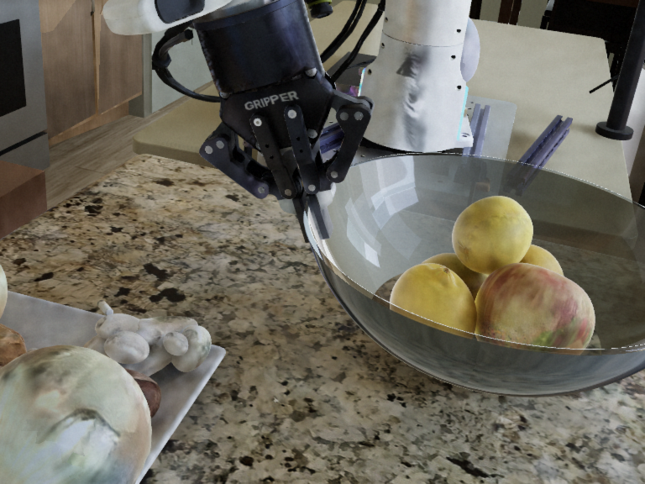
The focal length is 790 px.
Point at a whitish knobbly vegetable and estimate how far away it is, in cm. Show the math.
Location: (128, 336)
Edges: (96, 332), (208, 354)
Size in pixels = √((208 − 96)² + (354 − 332)²) = 114 px
Actual size ≈ 7.2 cm
Distance from the camera = focal length × actual size / size in pixels = 790 × 7.2 / 114 = 49.9 cm
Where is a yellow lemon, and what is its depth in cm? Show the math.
Location: (506, 229)
Edges: (454, 249), (530, 218)
Size in pixels = √((530 − 454)² + (249 − 218)²) = 82 px
Actual size ≈ 6.0 cm
Distance from the camera = focal length × actual size / size in pixels = 790 × 6.0 / 82 = 57.8 cm
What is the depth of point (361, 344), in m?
0.609
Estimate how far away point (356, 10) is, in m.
0.687
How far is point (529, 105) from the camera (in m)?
1.428
